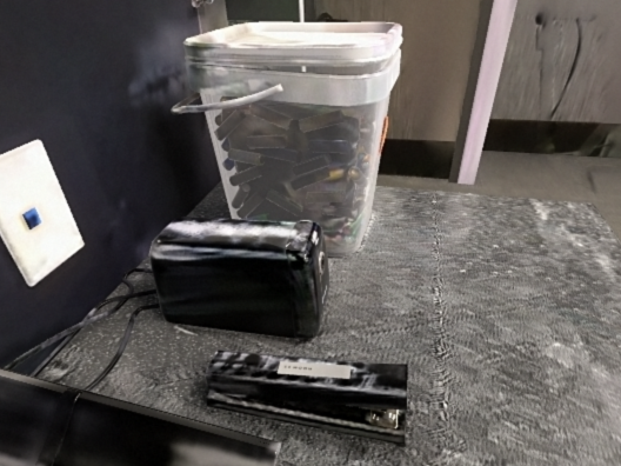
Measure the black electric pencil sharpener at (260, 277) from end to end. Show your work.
Actual size ≈ 17.3 cm
Edge pixels: (153, 274), (329, 280)
Size in pixels = √((329 - 153)² + (280 - 274)²) = 176 px
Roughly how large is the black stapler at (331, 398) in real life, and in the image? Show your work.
Actual size ≈ 15.9 cm
Edge pixels: (209, 389), (406, 404)
Size in pixels = √((406 - 209)² + (404 - 389)²) = 198 px
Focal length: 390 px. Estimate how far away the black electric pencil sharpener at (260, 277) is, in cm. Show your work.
Distance from the camera = focal length · actual size / size in pixels = 390 · 17.3 / 176 = 38.3 cm
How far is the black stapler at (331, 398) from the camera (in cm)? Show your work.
Distance from the camera = focal length · actual size / size in pixels = 390 · 15.9 / 198 = 31.3 cm
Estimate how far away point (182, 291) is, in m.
0.389
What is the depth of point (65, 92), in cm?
36.8
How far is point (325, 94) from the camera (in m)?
0.377
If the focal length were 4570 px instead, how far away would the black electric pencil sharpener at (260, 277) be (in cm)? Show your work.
Distance from the camera = focal length · actual size / size in pixels = 4570 · 17.3 / 176 = 449.2 cm
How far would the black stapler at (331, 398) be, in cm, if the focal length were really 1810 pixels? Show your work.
Distance from the camera = focal length · actual size / size in pixels = 1810 · 15.9 / 198 = 145.3 cm
